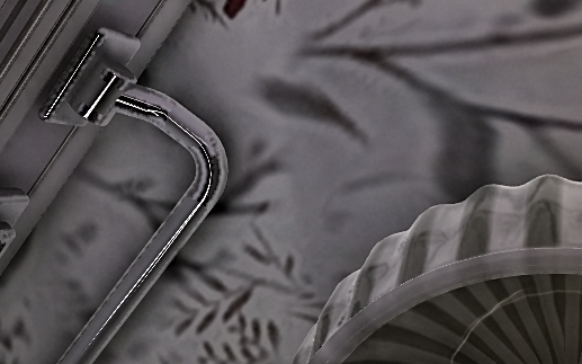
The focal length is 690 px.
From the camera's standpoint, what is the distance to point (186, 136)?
0.173 metres

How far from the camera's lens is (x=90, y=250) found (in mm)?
201

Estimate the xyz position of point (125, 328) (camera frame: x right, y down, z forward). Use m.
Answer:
(-0.046, 0.041, 0.196)

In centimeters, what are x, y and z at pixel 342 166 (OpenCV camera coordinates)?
(1.3, -0.4, 17.2)

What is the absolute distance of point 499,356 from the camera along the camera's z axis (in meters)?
0.151

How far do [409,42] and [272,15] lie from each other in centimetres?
3.7

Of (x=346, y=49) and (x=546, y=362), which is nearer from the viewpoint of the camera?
(x=546, y=362)

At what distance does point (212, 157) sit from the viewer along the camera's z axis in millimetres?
174

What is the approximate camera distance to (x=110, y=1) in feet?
0.546

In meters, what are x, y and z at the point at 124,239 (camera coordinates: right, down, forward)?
(-0.047, 0.016, 0.197)

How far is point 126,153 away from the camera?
0.196 metres

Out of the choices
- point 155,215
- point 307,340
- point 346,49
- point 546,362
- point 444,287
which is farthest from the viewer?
point 155,215

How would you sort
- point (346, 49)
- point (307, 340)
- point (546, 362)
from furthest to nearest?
point (346, 49) → point (546, 362) → point (307, 340)

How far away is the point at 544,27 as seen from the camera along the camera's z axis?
154mm

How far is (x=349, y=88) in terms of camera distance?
171mm

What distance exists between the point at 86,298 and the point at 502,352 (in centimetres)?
11.8

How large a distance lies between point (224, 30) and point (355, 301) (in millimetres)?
106

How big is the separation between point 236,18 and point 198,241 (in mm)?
60

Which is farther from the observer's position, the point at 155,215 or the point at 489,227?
the point at 155,215

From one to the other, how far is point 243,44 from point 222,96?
0.015 metres

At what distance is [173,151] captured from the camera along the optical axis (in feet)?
0.625

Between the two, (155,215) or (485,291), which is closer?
(485,291)
